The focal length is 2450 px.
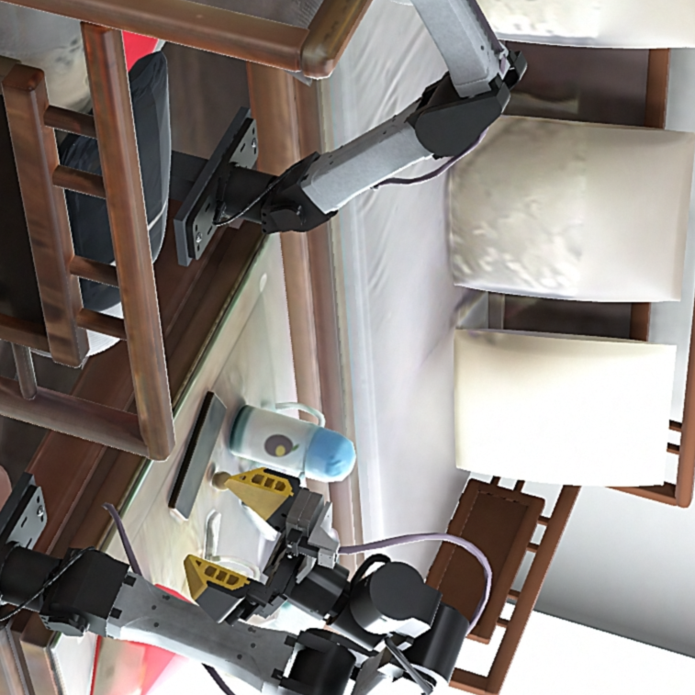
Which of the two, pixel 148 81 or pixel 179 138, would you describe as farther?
pixel 179 138

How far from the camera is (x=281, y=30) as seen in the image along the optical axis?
198.2cm

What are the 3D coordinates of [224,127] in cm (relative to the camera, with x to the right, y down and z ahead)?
(-22.6, -40.5, 449.6)

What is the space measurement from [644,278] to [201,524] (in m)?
1.464

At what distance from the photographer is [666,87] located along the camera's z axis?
4.260 metres

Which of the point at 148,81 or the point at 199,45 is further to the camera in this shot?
the point at 148,81

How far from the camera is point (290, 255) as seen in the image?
3.986m

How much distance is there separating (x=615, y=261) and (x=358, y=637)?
214.6cm

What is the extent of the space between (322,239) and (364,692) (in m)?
1.499

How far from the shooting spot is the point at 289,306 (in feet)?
13.421

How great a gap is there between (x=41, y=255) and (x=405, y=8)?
1636 mm

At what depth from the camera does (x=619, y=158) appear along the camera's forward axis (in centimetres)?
423.7

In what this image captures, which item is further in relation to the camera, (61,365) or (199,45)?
(61,365)

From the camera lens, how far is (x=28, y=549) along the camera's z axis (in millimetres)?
2656

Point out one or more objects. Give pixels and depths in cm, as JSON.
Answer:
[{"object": "tall bottle", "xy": [276, 441], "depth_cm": 324.8}]

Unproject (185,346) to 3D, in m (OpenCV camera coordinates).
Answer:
(-0.205, -0.001, 3.103)

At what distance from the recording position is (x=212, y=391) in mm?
3145

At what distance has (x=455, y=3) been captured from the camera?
2.696 metres
